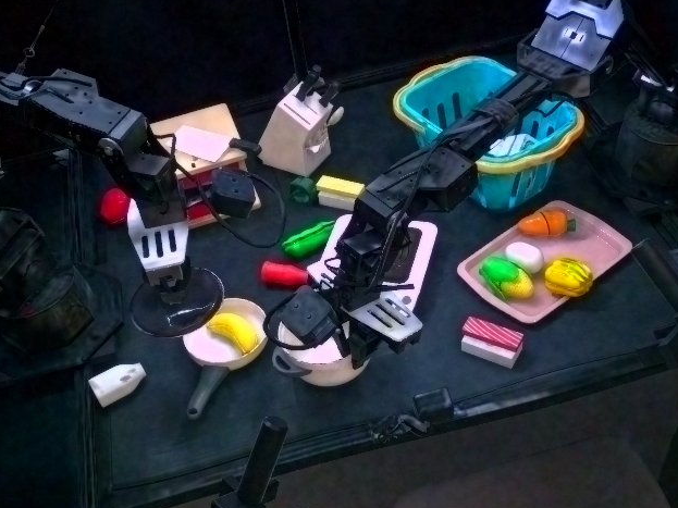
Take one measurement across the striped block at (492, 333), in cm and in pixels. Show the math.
True size ≈ 7.6 cm
Opposite edges: (464, 324), (521, 344)
Size in pixels = √((521 - 464)² + (344 - 324)²) = 60 px
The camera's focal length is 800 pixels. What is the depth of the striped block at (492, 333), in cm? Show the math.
Depth = focal length × true size / size in pixels = 800 × 7.6 / 60 = 101.3 cm
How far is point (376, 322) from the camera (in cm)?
86.8
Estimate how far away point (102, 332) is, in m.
1.118
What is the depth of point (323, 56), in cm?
145.3
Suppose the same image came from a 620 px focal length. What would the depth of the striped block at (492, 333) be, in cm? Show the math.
Depth = focal length × true size / size in pixels = 620 × 7.6 / 60 = 78.5 cm
